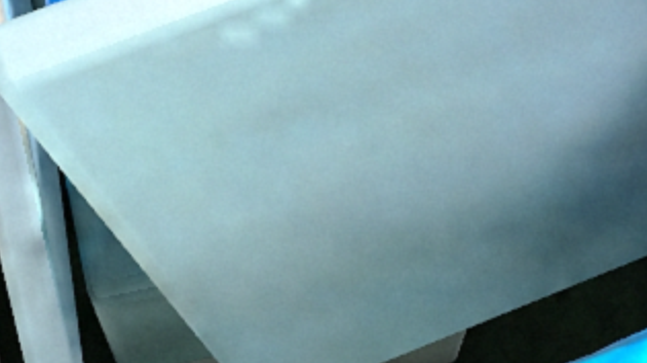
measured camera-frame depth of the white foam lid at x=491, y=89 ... 0.996 metres
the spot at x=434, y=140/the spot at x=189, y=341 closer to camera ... the spot at x=434, y=140
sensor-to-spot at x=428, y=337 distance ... 1.240 metres
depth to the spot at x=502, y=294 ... 1.221 metres
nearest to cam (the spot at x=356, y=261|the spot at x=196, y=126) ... the spot at x=196, y=126
